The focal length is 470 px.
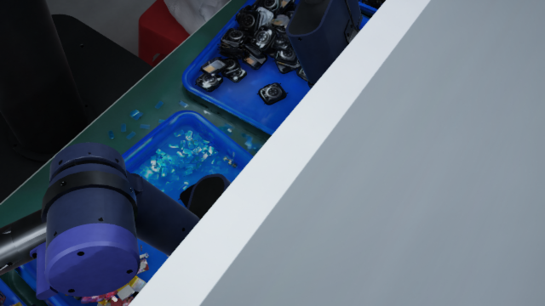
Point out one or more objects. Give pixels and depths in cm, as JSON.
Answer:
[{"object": "open housing", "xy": [207, 69], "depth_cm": 81.1}, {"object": "blue tray", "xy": [235, 165], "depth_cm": 73.4}, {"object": "black housing", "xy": [249, 20], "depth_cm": 84.1}]

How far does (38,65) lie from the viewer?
0.851 m

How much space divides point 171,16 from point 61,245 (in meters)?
1.128

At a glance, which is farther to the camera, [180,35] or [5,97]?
[180,35]

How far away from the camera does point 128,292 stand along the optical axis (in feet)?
1.996

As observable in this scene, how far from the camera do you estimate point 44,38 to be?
0.830 metres

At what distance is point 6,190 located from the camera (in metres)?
1.027

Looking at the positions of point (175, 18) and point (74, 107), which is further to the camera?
point (175, 18)

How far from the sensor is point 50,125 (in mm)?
988

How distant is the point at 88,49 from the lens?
125.0 centimetres

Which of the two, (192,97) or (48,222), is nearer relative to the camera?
(48,222)

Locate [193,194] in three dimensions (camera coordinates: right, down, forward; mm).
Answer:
(-86, 45, 518)

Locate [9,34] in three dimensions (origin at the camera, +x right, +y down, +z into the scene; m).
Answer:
(-0.424, -0.192, 0.764)

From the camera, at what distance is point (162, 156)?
72.3cm

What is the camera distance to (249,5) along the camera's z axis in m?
0.868

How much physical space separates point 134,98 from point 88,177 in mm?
479

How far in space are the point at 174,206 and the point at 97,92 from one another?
0.859 m

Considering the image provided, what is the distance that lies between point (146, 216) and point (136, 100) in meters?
0.429
